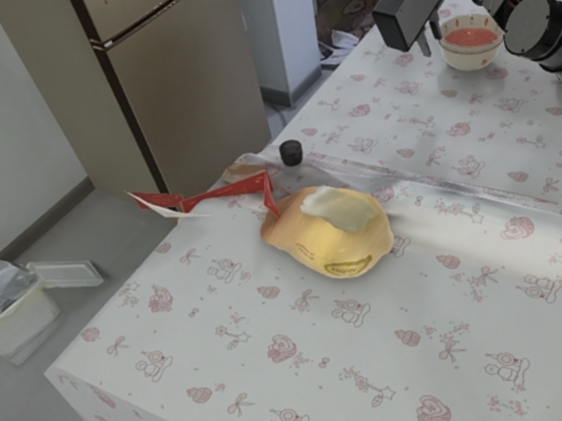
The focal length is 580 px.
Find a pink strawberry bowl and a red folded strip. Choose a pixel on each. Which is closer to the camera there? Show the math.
Pink strawberry bowl: at (469, 65), depth ≈ 113.9 cm
Red folded strip: at (250, 183), depth ≈ 91.7 cm
Depths: 91.7 < 113.9
Answer: red folded strip
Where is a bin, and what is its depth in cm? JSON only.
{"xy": [23, 311], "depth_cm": 175.0}
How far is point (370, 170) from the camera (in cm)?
101.7
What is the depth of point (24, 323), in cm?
176.7
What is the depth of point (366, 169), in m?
1.02
